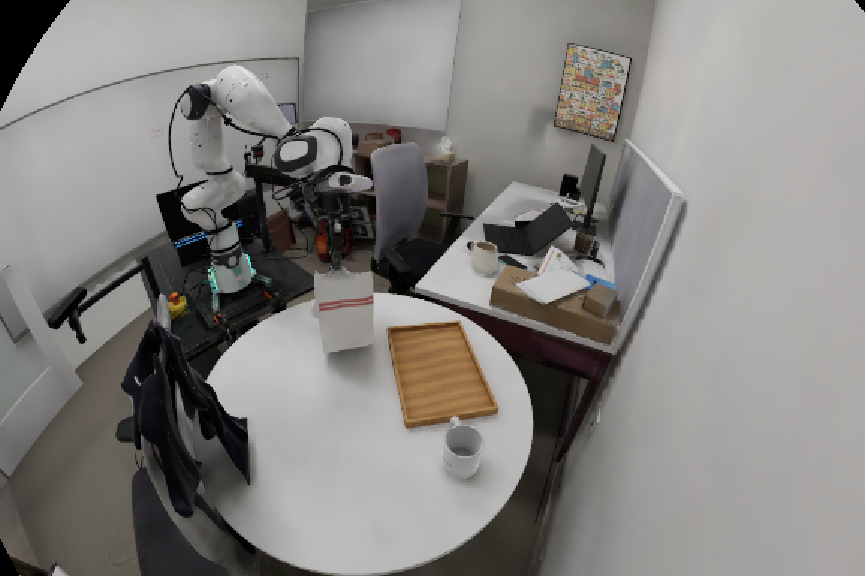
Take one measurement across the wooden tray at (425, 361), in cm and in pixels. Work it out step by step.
Real span ~ 20.7 cm
Edge pixels: (399, 378), (472, 363)
Apparent span = sqrt((472 - 399)**2 + (378 - 363)**2) = 75 px
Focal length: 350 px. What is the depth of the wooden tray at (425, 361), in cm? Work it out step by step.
Distance from the camera = focal length * real span / apparent span = 350 * 20.7 / 75 = 96.6 cm
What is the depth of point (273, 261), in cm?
128.8
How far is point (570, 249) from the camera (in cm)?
170.7
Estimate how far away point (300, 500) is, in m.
0.606
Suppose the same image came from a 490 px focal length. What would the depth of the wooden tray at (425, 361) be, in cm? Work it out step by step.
Distance from the camera = focal length * real span / apparent span = 490 * 20.7 / 75 = 135.2 cm
